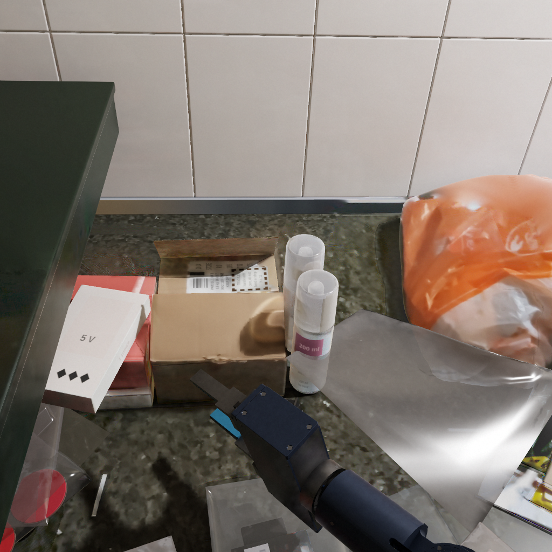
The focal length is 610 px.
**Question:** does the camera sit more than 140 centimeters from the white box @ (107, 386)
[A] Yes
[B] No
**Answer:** [B]

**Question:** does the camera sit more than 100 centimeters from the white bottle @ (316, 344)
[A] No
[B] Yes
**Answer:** [A]

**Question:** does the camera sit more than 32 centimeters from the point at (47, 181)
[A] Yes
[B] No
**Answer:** [A]

